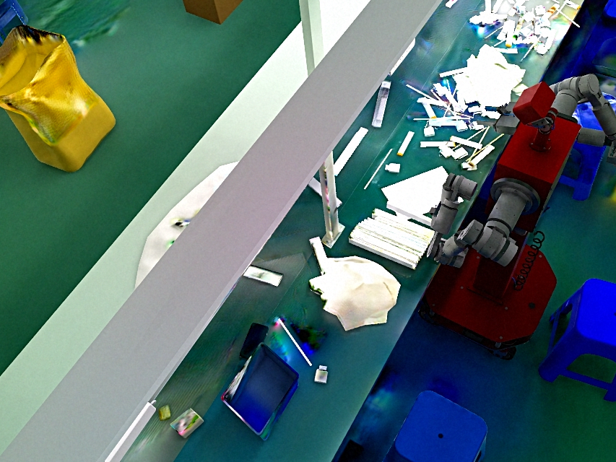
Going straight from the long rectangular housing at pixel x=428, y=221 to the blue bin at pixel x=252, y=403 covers 0.94 meters.
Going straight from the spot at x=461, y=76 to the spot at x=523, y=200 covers 1.05 meters.
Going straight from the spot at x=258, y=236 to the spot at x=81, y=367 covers 0.32 meters.
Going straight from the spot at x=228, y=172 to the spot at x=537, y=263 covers 1.59 meters.
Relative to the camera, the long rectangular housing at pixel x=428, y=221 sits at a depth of 2.37 meters.
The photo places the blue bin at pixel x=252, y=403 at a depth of 2.11 meters.
